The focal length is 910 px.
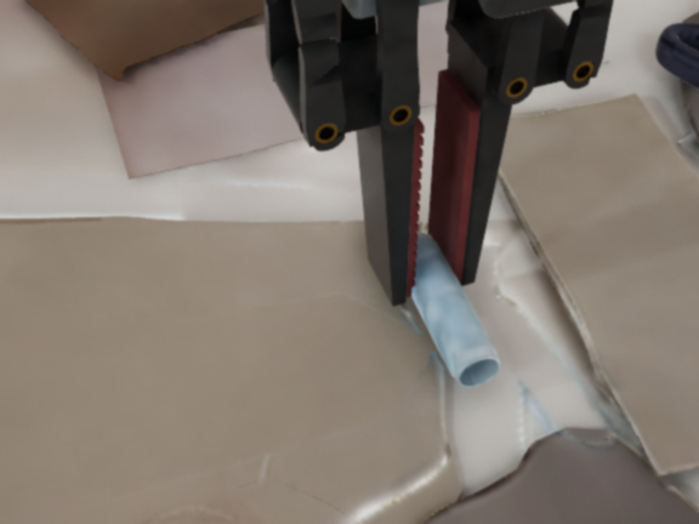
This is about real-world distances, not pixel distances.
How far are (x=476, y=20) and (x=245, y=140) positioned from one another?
15.0cm

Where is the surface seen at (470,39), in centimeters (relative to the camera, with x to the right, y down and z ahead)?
(3.2, -5.9, 24.1)

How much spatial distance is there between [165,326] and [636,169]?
190mm

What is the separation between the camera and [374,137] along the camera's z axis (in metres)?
0.24

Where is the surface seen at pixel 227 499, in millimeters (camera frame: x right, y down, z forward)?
(-35, 68, 262)

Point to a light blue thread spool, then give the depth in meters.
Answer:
(459, 323), 0.272 meters

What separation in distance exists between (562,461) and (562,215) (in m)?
0.10

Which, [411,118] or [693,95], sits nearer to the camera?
[411,118]

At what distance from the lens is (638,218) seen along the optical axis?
0.34m

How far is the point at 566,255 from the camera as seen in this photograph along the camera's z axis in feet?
1.06

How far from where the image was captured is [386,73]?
216 mm

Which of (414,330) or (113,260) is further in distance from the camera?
(113,260)

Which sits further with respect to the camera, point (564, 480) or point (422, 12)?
point (422, 12)

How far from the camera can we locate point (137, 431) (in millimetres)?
278

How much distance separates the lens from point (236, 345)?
0.30 meters

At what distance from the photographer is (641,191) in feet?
1.14

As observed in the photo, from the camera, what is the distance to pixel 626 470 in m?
0.27

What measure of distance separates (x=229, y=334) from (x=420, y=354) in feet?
0.21
